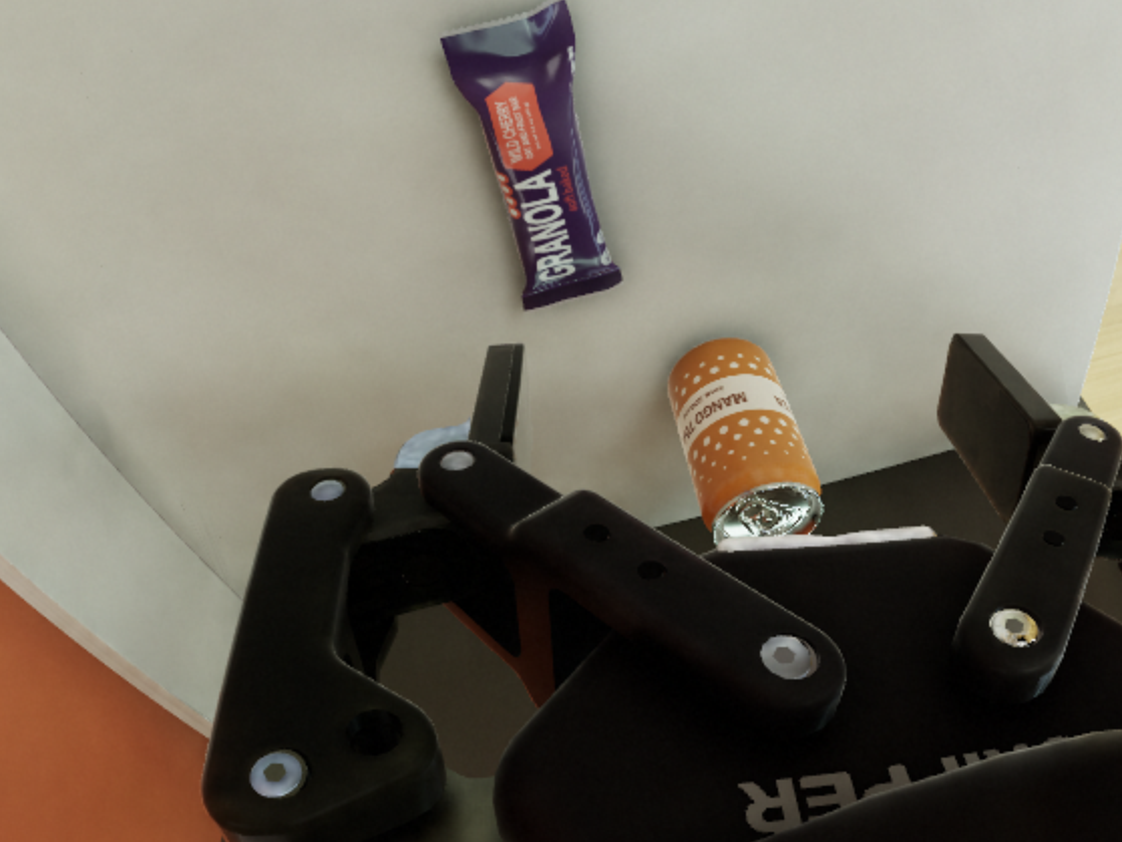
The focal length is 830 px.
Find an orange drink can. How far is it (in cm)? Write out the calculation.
Pixel: (771, 471)
Opposite edges: (685, 457), (797, 426)
Span in the image = sqrt((797 - 685)**2 + (457 - 426)**2) = 116 px
True span ~ 5.5 cm
Distance = focal length * true span / span in the image = 830 * 5.5 / 116 = 39.4 cm
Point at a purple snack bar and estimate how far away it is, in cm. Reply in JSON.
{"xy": [523, 131], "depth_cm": 30.7}
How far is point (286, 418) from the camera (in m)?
0.419
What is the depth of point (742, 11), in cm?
29.9
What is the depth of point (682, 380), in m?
0.416
